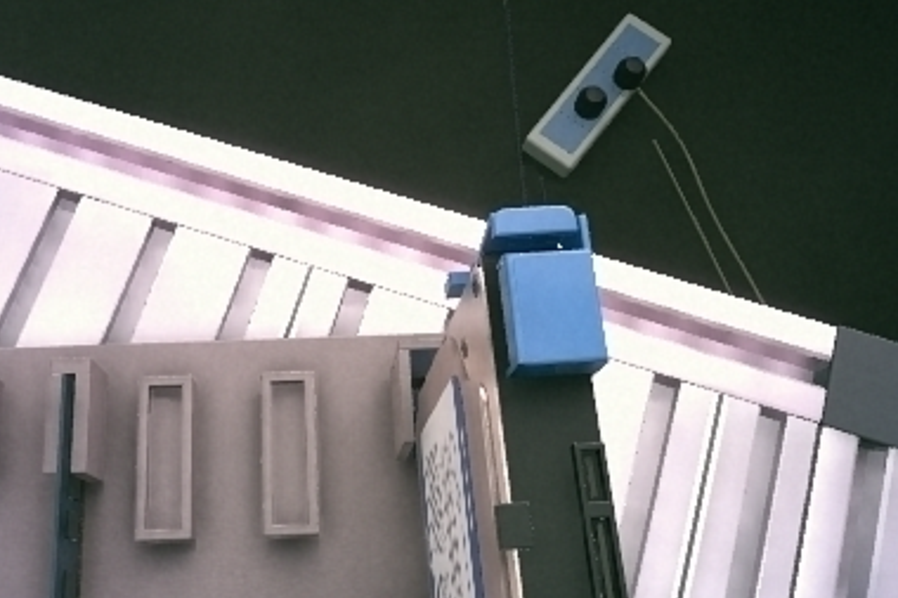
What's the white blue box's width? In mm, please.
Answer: For the white blue box, the width is 76 millimetres.
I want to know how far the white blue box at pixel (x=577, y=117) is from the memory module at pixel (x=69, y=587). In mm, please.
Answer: The direct distance between the white blue box at pixel (x=577, y=117) and the memory module at pixel (x=69, y=587) works out to 1087 millimetres.
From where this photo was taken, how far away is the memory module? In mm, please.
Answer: Relative to the camera, the memory module sits at a depth of 288 millimetres.
